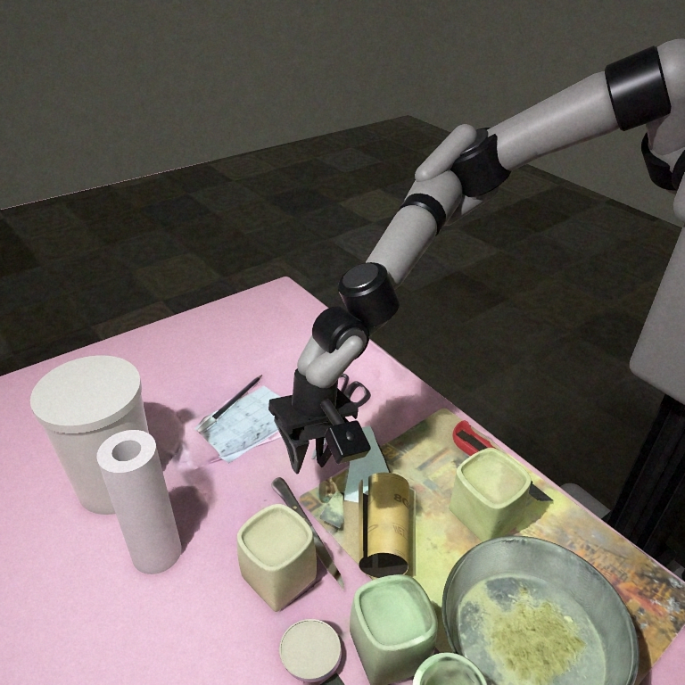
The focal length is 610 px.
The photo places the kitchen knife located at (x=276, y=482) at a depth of 37.4 inches.
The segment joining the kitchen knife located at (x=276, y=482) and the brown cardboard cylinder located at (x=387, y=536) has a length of 8.4 inches.
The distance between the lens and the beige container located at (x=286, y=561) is 29.5 inches.
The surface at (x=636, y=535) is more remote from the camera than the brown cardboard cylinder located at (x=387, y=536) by 18.7 inches.
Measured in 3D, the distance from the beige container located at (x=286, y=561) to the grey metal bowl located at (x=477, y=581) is 10.6 inches.
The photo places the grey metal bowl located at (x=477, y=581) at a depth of 32.6 inches.
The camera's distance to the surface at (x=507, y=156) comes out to 33.1 inches.
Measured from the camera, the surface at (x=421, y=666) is 26.4 inches away.
